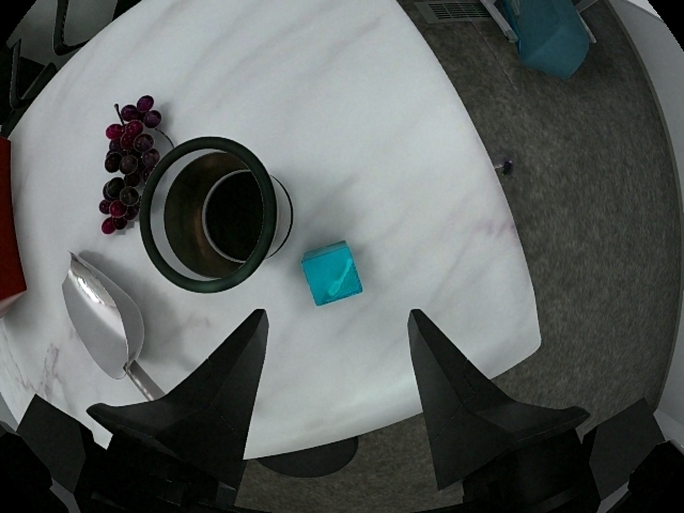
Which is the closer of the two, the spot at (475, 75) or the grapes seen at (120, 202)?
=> the grapes seen at (120, 202)
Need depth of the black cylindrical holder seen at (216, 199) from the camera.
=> 229 mm
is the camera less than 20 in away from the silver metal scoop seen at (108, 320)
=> yep
